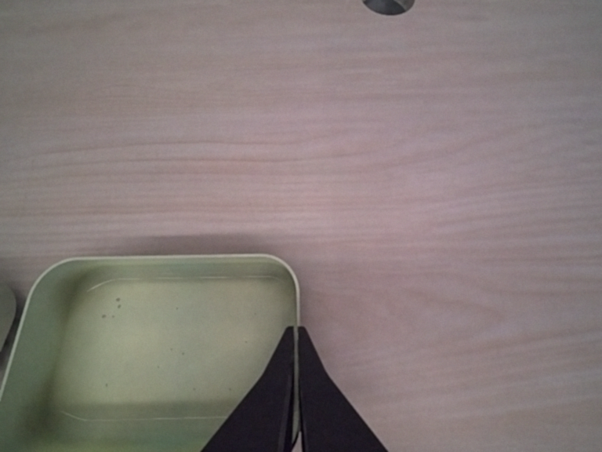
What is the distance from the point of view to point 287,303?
0.418 ft

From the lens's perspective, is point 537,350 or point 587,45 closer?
point 537,350

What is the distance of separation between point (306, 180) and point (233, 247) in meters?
0.069

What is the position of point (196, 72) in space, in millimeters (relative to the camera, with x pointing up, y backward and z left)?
(125, -191, 85)

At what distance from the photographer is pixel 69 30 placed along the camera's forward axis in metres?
0.201

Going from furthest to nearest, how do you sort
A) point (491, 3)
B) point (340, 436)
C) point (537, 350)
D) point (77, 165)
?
point (491, 3), point (77, 165), point (537, 350), point (340, 436)

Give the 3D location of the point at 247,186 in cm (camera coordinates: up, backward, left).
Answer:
(2.8, -16.5, 3.8)

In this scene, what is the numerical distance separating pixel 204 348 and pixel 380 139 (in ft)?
0.582

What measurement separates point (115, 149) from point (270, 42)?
0.494ft

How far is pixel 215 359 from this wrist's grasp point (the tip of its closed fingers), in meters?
0.050

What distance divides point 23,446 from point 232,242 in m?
0.119

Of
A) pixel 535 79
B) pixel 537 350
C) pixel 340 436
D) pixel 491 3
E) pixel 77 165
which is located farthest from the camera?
pixel 491 3

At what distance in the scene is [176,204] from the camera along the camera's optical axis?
162 millimetres

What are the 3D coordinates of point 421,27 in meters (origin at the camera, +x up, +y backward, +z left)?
(0.173, -0.205, -0.105)

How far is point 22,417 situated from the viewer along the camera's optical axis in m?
0.098

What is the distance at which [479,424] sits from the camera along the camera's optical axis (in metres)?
0.130

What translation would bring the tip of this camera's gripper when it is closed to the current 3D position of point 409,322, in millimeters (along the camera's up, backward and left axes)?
(-10, -41, -68)

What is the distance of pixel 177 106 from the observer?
0.182m

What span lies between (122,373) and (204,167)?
5.07 inches

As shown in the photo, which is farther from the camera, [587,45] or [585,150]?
[587,45]

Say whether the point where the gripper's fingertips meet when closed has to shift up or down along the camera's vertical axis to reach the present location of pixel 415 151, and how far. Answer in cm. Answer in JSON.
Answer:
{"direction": "up", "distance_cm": 10.3}

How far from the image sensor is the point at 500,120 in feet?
0.595

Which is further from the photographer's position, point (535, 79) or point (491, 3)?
point (491, 3)

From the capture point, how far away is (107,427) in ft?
0.362

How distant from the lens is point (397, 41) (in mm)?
201

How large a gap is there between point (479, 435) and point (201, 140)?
252mm

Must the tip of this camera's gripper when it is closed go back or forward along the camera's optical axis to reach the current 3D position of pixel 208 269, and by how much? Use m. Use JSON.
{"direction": "forward", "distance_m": 0.028}
